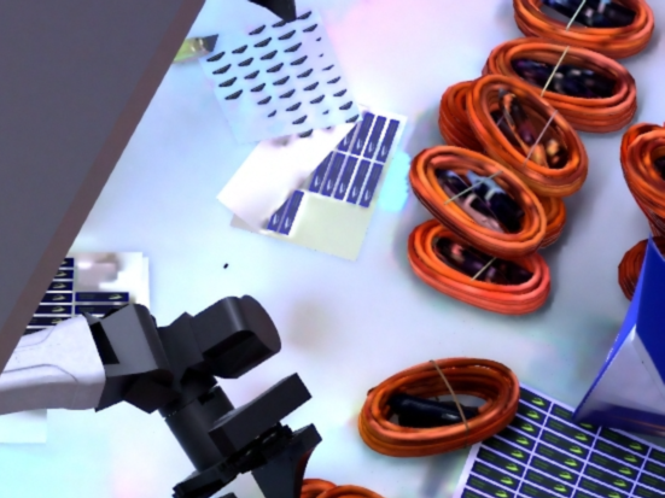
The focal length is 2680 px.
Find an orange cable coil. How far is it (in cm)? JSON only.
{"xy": [500, 391], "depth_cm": 247.8}
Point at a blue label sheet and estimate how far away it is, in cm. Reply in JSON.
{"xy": [344, 183], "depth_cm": 263.9}
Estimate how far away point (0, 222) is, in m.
1.520
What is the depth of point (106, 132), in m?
1.548
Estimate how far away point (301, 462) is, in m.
2.319
